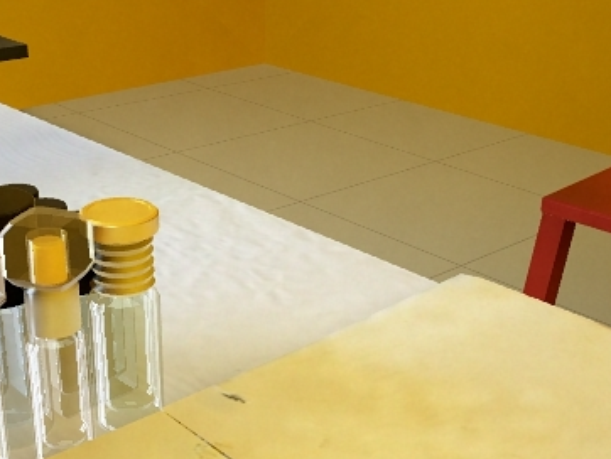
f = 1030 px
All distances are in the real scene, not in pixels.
Q1. need distance pixel column 173, row 201 to pixel column 125, row 255
Use a full sentence.
A1. As the crow flies, pixel column 173, row 201 to pixel column 125, row 255 is 0.27 m.

Q2. How much distance separates the camera from pixel column 434, row 453? Use a full sentence.
A2. The distance from the camera to pixel column 434, row 453 is 0.37 m.

Q3. What's the camera depth reading for pixel column 173, row 201? Use a full sentence.
A3. The distance between the lens and pixel column 173, row 201 is 0.63 m.

Q4. How far is pixel column 189, row 208 from me, looking through this camera? Tell me briefly.
A4. The depth of pixel column 189, row 208 is 0.62 m.

